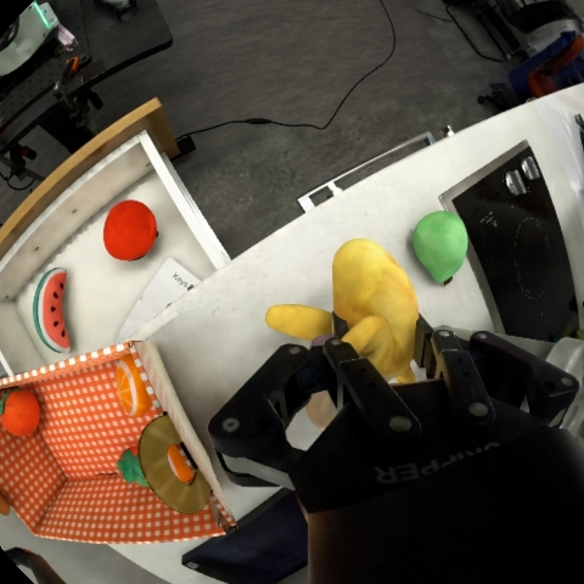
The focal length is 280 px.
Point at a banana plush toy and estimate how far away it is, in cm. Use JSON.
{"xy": [366, 301], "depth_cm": 14.2}
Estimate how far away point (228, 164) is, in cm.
105.8
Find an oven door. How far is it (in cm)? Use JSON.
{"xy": [302, 200], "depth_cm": 56.4}
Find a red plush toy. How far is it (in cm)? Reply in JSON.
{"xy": [129, 241], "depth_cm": 29.3}
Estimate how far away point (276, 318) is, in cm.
16.7
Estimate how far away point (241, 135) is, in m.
1.06
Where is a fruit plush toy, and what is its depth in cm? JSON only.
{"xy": [28, 420], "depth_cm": 15.6}
